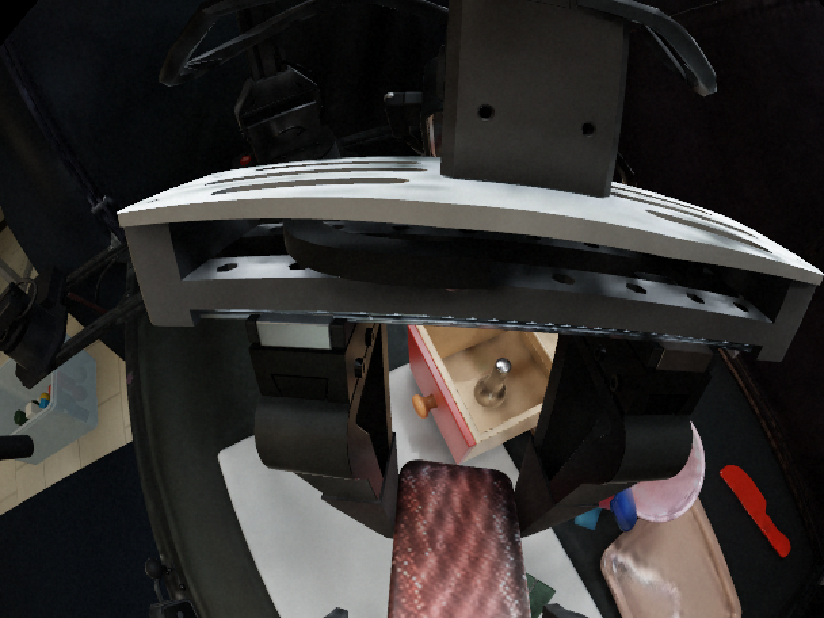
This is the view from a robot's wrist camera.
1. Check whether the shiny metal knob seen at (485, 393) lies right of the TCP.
yes
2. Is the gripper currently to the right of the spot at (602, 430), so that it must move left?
no
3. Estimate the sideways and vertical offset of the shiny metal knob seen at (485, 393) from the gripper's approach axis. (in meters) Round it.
0.05 to the right, 0.02 up
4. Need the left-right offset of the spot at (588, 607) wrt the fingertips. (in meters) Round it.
0.15 to the right
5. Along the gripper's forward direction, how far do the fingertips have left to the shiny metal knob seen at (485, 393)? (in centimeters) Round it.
25
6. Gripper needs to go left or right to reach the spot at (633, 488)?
right
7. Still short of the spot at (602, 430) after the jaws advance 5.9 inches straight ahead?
yes
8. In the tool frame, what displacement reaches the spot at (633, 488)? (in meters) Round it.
0.20 to the right, 0.07 down, 0.21 forward
